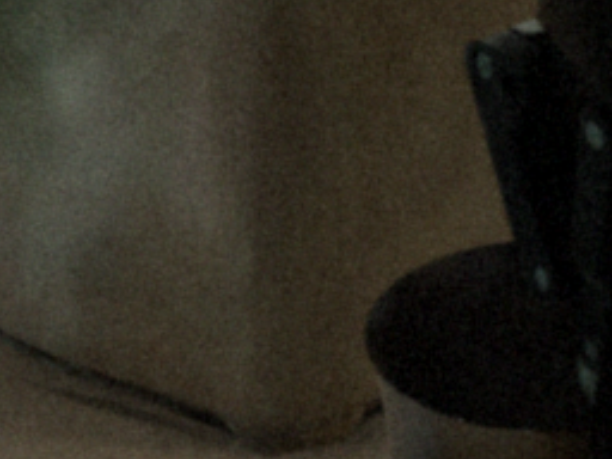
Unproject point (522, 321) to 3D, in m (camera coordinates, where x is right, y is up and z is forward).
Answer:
(0.048, -0.020, 1.600)

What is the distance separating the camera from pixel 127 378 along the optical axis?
74.29 inches

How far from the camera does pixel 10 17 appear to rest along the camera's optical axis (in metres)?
1.834

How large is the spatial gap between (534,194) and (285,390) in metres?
0.337

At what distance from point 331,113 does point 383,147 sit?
0.074ft

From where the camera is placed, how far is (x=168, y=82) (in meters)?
1.805

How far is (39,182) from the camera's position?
1.861 m

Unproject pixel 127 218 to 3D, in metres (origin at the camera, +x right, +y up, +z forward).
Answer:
(-0.046, 0.003, 1.845)

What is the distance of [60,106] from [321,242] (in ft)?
0.248

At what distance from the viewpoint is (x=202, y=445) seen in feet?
6.139

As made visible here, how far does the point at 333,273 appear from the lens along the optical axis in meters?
1.836

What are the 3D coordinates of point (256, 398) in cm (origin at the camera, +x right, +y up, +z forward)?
(-1.3, -4.4, 185.6)

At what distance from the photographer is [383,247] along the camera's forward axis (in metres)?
1.842

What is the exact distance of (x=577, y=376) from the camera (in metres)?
1.606

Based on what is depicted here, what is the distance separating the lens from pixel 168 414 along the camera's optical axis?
6.181ft
